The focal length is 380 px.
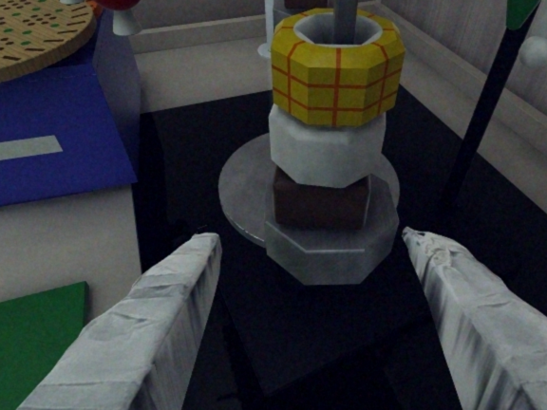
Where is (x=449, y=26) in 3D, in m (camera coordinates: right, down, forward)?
(0.251, -0.255, 0.532)

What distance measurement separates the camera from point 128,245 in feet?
1.07

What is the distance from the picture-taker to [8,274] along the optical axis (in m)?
0.31

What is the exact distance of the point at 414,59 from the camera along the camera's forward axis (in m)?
0.55

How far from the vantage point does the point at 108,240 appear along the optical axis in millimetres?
330

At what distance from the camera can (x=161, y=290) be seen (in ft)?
0.26

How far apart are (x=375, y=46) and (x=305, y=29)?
0.70 inches

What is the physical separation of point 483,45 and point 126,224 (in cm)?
47.9

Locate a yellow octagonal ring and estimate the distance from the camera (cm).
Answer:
(365,91), 7.6 cm

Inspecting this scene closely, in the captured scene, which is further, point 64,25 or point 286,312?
point 64,25

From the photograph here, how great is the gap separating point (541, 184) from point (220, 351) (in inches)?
13.10

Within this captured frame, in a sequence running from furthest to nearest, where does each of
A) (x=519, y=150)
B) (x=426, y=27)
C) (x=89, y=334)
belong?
1. (x=426, y=27)
2. (x=519, y=150)
3. (x=89, y=334)

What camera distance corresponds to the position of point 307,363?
238mm

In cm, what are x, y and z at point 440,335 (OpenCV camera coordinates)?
(3.7, 2.9, 8.3)

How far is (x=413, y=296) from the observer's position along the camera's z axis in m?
0.27

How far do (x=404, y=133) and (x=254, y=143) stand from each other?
0.756ft

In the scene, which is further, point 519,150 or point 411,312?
point 519,150

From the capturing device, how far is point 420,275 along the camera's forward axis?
98 mm
